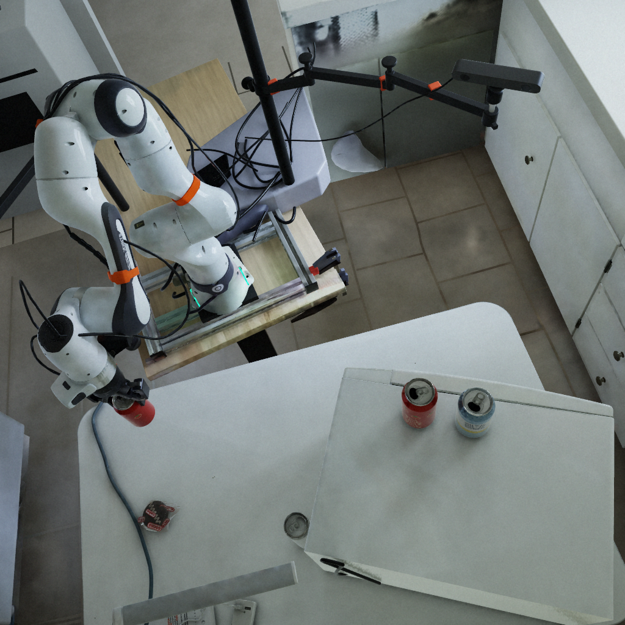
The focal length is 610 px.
> What's the distance to the light blue can at (476, 403) from the camera position in meters? Round it. Digits only.
1.1
> If you measured from the camera, would the dark blue power cable at (146, 552) or the surface at (594, 295) be closer?
dark blue power cable at (146, 552)
> So is the surface at (57, 304) further from the camera than 0.7 metres, would you say?
Yes
> Of the red can at (415, 412) and the brown wrapped snack at (149, 520), which has the smaller depth?
red can
> Give me the range from the camera to the surface at (424, 426). Report lengths in meters. Round it. Digits only.
1.2
> whether the surface at (406, 528) is farther from the viewer than the surface at (147, 577)
No
